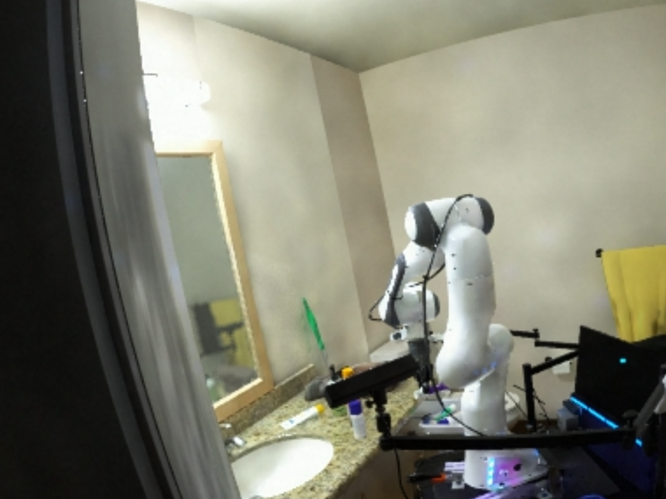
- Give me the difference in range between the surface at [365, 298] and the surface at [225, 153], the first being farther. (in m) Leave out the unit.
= 0.80
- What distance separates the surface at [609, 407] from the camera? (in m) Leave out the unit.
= 1.11
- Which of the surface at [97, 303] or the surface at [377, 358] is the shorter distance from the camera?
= surface at [97, 303]
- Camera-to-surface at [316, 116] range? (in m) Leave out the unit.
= 2.48
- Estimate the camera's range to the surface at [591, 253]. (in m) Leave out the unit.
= 2.47
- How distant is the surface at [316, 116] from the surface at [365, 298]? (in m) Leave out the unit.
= 1.01
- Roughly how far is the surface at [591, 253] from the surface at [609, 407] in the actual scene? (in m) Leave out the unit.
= 1.59
